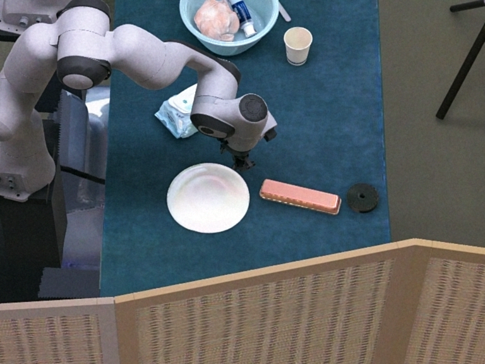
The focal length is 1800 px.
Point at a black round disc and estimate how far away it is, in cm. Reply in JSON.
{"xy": [366, 203], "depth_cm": 450.5}
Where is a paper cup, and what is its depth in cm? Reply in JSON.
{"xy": [298, 42], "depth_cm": 475.8}
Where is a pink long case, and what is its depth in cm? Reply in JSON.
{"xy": [273, 189], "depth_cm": 451.5}
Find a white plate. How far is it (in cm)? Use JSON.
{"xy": [199, 185], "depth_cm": 452.6}
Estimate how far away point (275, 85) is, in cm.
471.9
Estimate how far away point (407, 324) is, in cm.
361.8
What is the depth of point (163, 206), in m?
4.512
